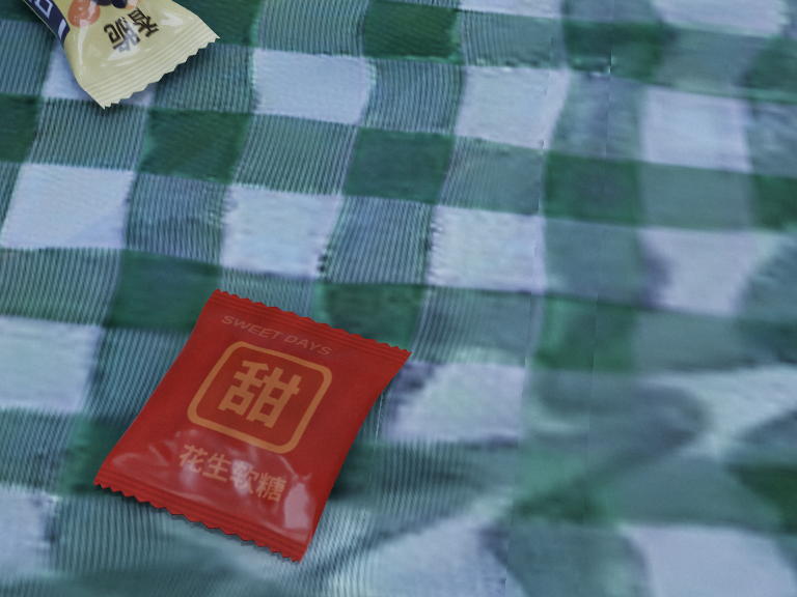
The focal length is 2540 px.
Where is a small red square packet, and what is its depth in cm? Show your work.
Position in the image: (276, 400)
Edge pixels: (166, 372), (342, 465)
Span in the image = √((342 - 166)² + (465 - 372)²) = 199 px
Actual span ≈ 5.3 cm
Distance from the camera = focal length × actual span / span in the image = 2540 × 5.3 / 199 = 67.6 cm
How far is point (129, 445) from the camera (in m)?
0.629
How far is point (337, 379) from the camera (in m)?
0.643
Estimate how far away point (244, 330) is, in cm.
65.6
